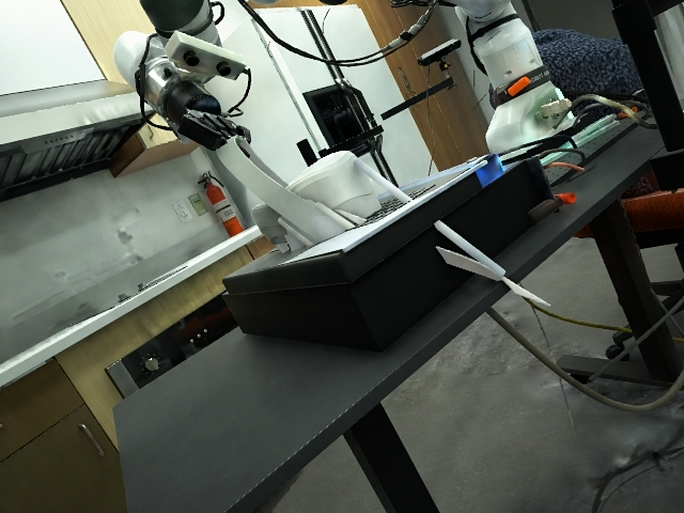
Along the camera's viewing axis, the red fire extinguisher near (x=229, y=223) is 7.9 ft out.
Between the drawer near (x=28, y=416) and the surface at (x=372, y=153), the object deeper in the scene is the surface at (x=372, y=153).
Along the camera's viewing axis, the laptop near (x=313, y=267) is 1.7 ft out.
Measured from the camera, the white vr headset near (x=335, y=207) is 1.9 ft away.
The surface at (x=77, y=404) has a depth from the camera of 4.2 ft.
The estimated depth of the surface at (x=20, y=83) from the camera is 5.3 ft.
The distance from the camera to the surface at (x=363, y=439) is 2.3 ft.
